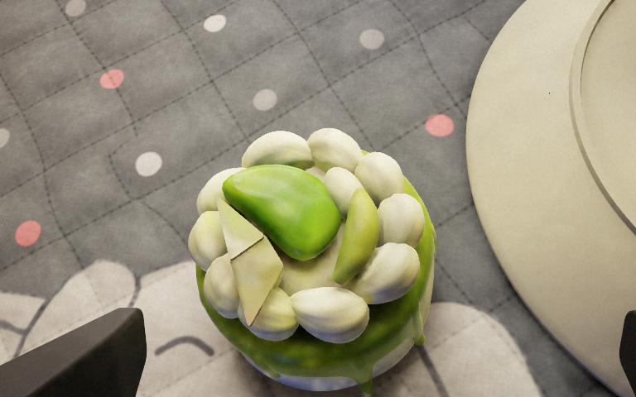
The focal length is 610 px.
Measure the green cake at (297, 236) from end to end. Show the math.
Real span: about 6.8 cm
Edges: (232, 168), (408, 352)
Span in pixels = sqrt((408 - 232)^2 + (352 - 168)^2) = 255 px
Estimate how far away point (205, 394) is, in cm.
18.4
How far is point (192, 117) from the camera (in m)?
0.230
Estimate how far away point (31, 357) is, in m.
0.086
